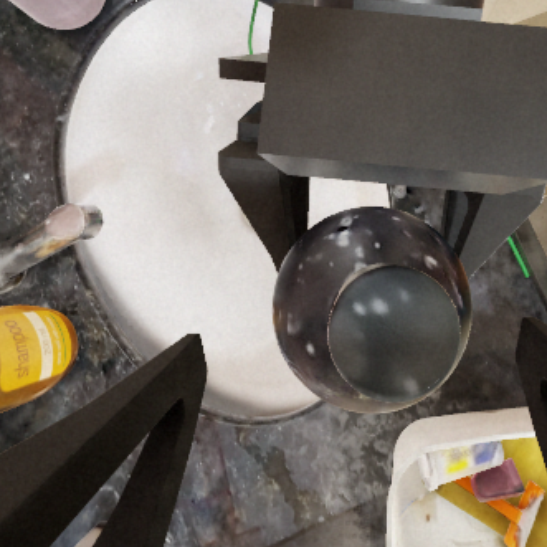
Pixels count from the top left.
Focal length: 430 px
Is the chrome tap at (80, 223) less than 140 millimeters from the camera? Answer yes or no.
=> No
What is the distance between the surface at (154, 70) and the chrome tap at (80, 223), measured point to point in mm? Leave out the unit.
=> 236
Work out how far the surface at (91, 65) is from the camera's viewpoint. Give it in mm. Leave out the unit.
=> 433
From this vantage point, how far off is the surface at (156, 336) in mm? Leave out the unit.
=> 459
Determine whether the surface at (157, 546) is positioned farther from the camera than the surface at (154, 70). Answer yes or no.
=> No
